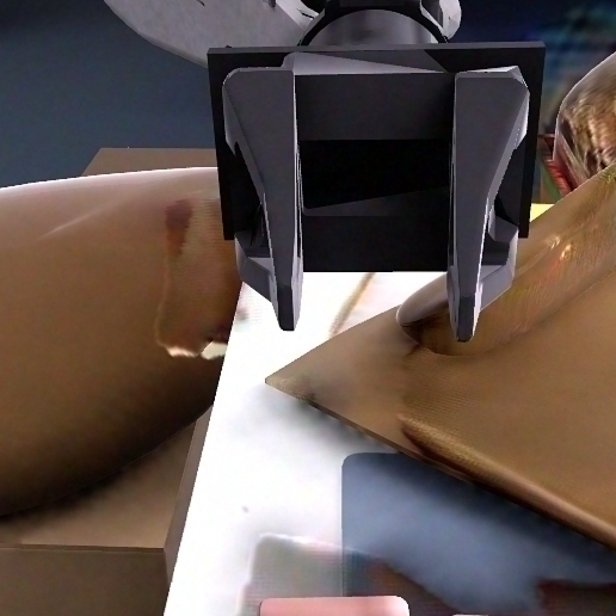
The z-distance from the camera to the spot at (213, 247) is 115.5 cm.
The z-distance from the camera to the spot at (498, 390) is 57.2 cm.
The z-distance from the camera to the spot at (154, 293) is 105.3 cm.
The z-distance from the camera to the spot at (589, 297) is 69.4 cm.
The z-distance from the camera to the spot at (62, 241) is 112.8 cm.
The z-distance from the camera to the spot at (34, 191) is 134.9 cm.
